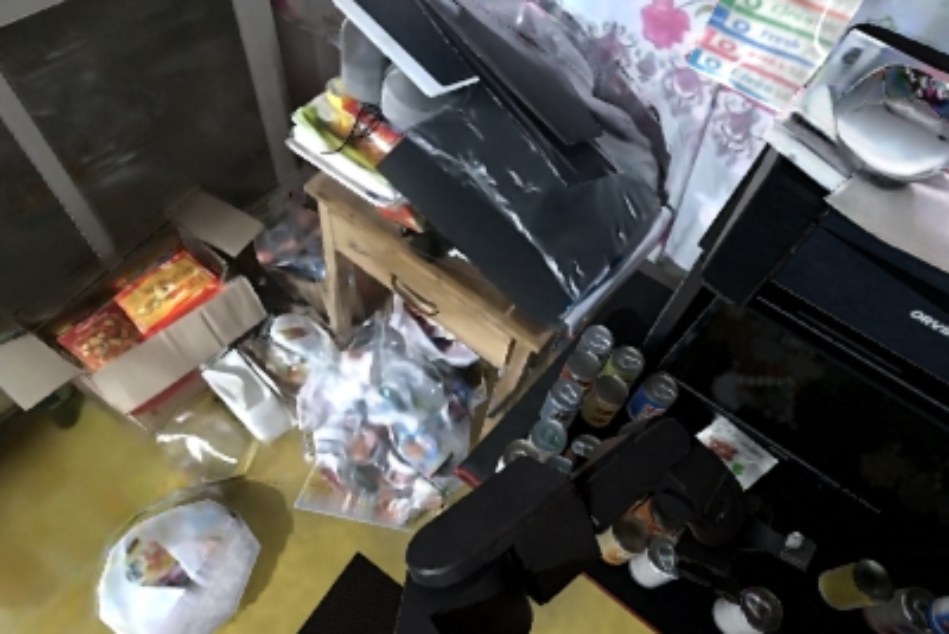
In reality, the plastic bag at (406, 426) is 44.3 cm wide.
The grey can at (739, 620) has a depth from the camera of 78.9 cm.
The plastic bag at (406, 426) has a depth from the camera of 151.5 cm.
